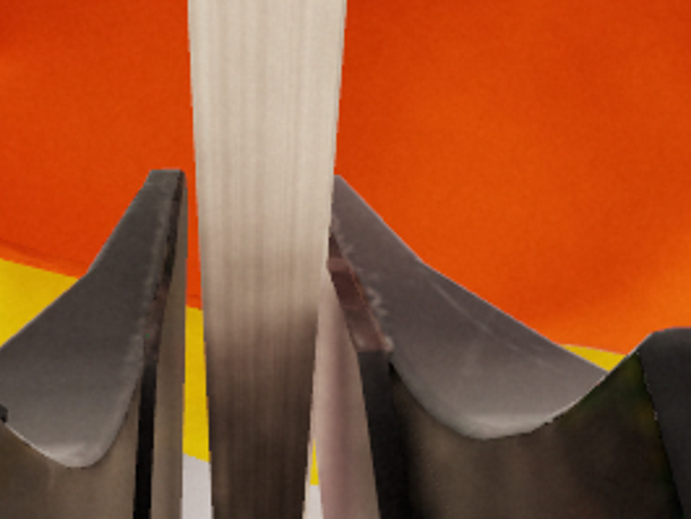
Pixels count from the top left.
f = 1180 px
Distance from camera to the spot at 614,332 minus distance to the spot at 50,426: what is it?
=> 15.5 inches
How far away does the spot at 561,319 sit from the point where this was shot?
=> 18.1 inches
Is the spot at 58,40 more distant from the camera than 30 inches?
=> no
How much distance separates the camera from the spot at 574,50?
=> 16.9 inches
What depth does the camera see the spot at 598,298 at?
=> 18.1 inches
Is the separation between the spot at 551,202 and the camera under 8 inches?
=> no
